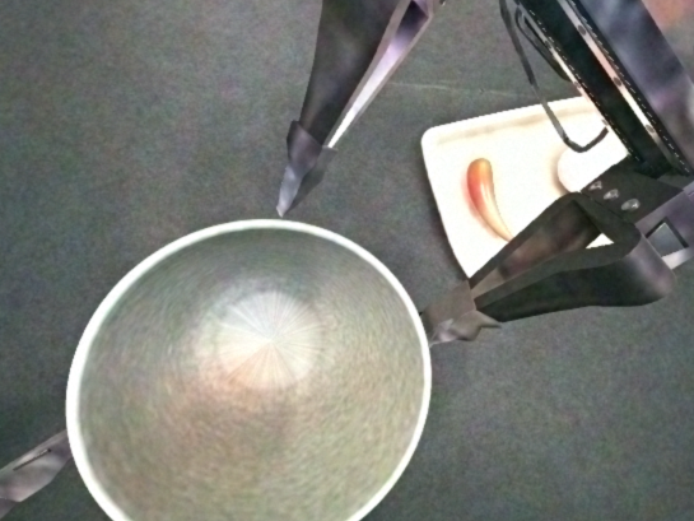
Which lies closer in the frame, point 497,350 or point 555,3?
point 555,3

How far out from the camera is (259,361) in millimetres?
189

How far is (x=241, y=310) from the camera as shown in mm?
189

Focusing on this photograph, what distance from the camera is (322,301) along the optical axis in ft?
0.626

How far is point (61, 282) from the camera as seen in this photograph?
0.831ft

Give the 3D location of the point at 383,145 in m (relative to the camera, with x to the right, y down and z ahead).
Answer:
(0.034, -0.094, 0.294)

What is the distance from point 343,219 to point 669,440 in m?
0.312

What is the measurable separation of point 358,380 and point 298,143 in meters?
0.115

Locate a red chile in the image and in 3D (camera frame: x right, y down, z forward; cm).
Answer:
[480, 198], at (10.8, -4.7, 26.5)

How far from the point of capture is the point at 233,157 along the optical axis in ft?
0.936

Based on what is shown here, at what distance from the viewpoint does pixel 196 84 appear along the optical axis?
0.989 ft

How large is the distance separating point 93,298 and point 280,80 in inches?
8.81

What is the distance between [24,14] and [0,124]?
0.098 meters

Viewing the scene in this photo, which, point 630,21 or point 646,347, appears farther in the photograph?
point 646,347

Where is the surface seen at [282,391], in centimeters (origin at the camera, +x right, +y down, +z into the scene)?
(-3.6, 7.6, 18.9)

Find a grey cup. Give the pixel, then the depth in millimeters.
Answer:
(254, 358), 189 millimeters

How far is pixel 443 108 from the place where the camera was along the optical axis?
1.008 feet

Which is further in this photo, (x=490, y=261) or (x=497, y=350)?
(x=497, y=350)

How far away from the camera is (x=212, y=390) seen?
0.173m
